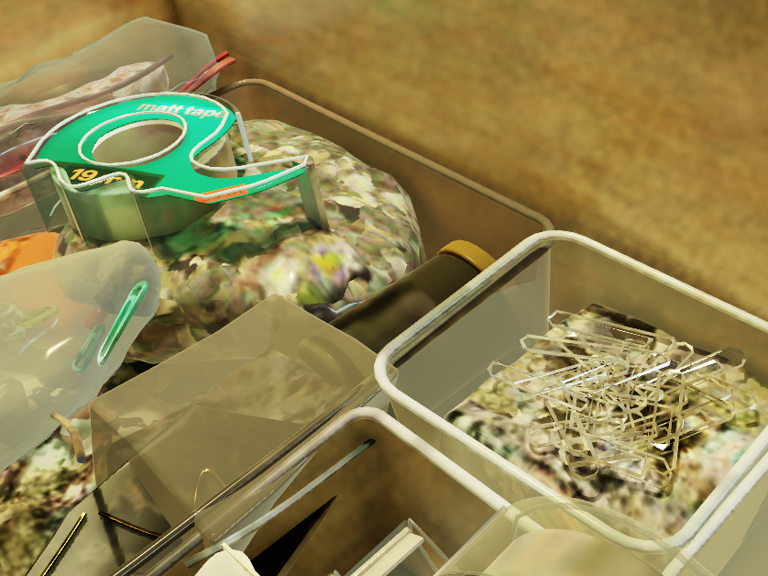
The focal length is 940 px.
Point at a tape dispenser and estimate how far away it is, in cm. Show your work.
Pixel: (148, 173)
Edge pixels: (24, 177), (316, 172)
Size in the image = sqrt((316 - 24)**2 + (177 - 172)**2) = 292 px
Physical size ~ 8.6 cm
Distance = focal length * physical size / size in the image = 940 * 8.6 / 292 = 27.7 cm
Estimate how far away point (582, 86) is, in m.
0.23
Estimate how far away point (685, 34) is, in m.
0.20
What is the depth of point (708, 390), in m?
0.22
